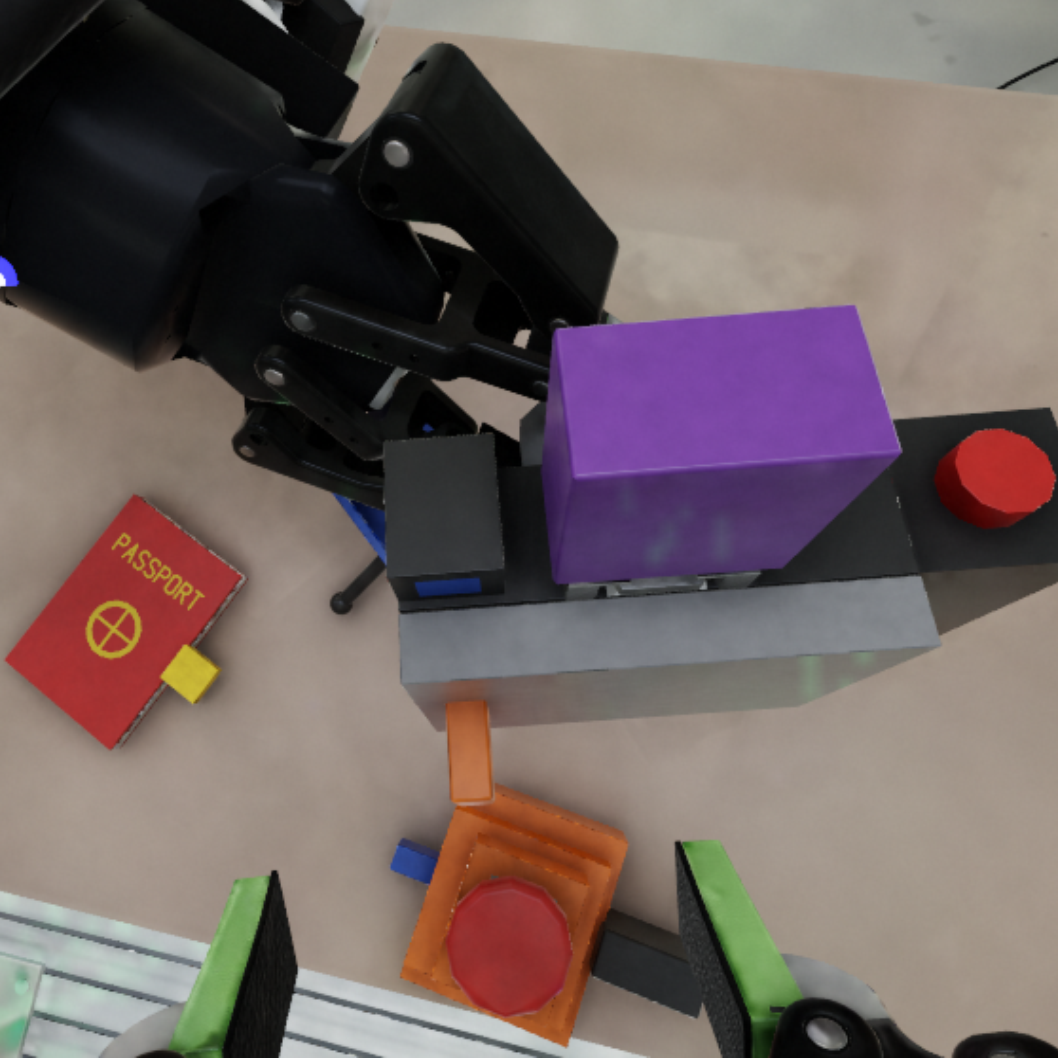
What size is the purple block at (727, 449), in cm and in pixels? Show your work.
Physical size ≈ 5.4 cm
Edges: (542, 465), (896, 436)
Apparent size = √((896 - 542)² + (465 - 436)²) = 355 px
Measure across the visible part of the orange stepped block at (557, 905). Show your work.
Physical size ≈ 10.8 cm
Edges: (509, 1023), (593, 821)
Apparent size = √((593 - 509)² + (1023 - 821)²) = 219 px
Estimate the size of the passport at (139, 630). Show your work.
Physical size ≈ 12.6 cm
Edges: (72, 717), (206, 546)
Apparent size = √((206 - 72)² + (717 - 546)²) = 217 px
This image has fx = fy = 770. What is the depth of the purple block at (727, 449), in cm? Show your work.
Depth = focal length × physical size / apparent size = 770 × 5.4 / 355 = 11.7 cm
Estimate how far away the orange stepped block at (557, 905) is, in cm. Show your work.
Depth = focal length × physical size / apparent size = 770 × 10.8 / 219 = 38.0 cm
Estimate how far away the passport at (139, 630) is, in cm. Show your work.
Depth = focal length × physical size / apparent size = 770 × 12.6 / 217 = 44.7 cm
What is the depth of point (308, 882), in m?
0.44
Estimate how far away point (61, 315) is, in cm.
16.9
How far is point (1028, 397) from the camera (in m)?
0.45
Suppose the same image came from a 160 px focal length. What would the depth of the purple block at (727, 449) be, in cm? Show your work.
Depth = focal length × physical size / apparent size = 160 × 5.4 / 355 = 2.4 cm
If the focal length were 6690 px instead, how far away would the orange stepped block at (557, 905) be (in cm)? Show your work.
Depth = focal length × physical size / apparent size = 6690 × 10.8 / 219 = 329.9 cm
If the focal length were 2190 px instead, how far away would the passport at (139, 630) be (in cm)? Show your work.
Depth = focal length × physical size / apparent size = 2190 × 12.6 / 217 = 127.2 cm
